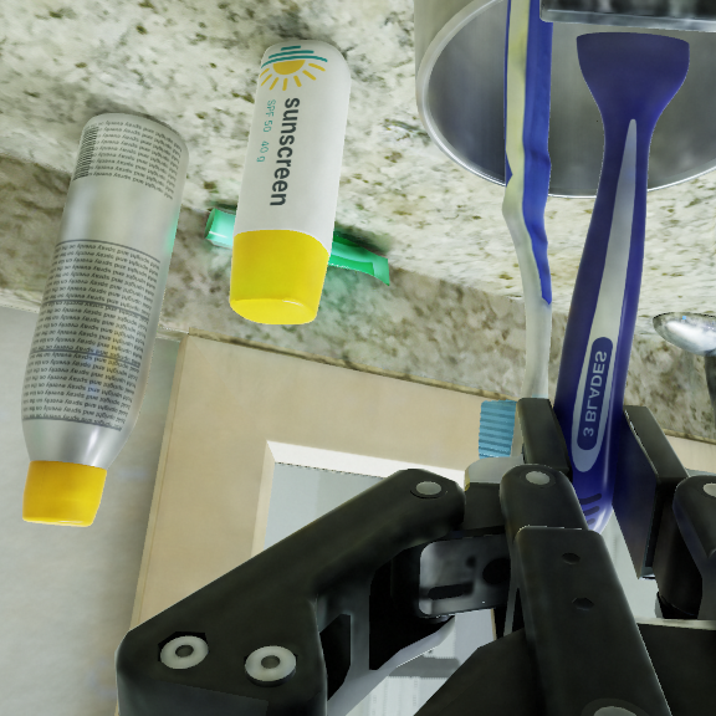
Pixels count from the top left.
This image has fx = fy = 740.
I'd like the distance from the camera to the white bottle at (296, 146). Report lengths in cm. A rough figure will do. Approximately 29 cm.
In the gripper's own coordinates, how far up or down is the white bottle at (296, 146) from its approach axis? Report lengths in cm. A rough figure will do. Up by 6 cm.
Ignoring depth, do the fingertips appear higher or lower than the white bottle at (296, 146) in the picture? Lower.
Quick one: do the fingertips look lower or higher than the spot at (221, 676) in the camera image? Higher.
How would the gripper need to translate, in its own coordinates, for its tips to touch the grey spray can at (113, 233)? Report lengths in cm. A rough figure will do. Left by 19 cm, up by 2 cm, forward by 18 cm.
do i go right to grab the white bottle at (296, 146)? No.
